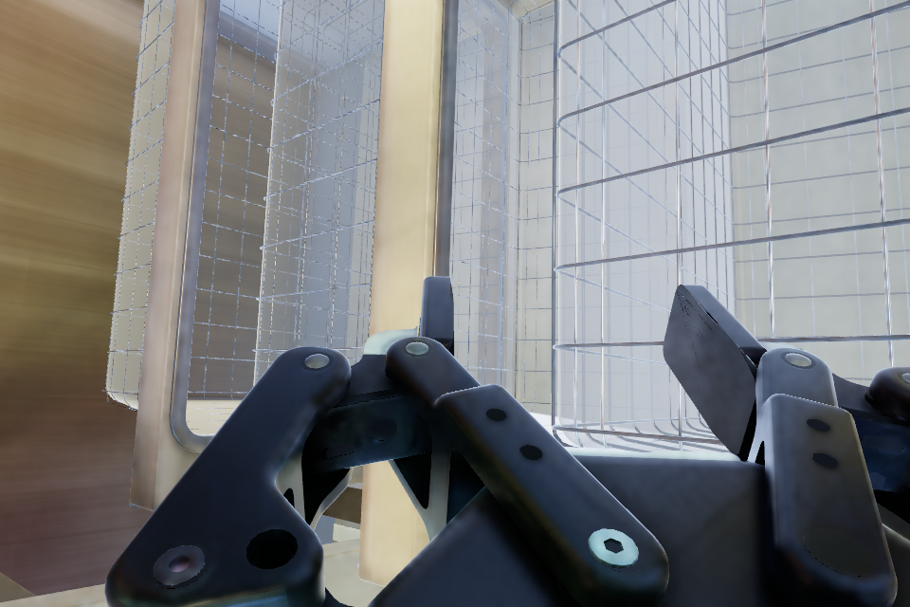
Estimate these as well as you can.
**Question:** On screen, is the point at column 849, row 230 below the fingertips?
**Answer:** No.

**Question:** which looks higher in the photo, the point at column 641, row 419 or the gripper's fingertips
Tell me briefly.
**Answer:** In the photo, the gripper's fingertips appear higher than the point at column 641, row 419.

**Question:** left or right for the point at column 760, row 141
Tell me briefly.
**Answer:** I'd say right.

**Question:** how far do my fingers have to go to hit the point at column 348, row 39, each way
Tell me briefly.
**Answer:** 87 mm left, 60 mm up and 257 mm forward.

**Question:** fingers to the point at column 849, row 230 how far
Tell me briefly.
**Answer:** I'd put it at 107 mm.

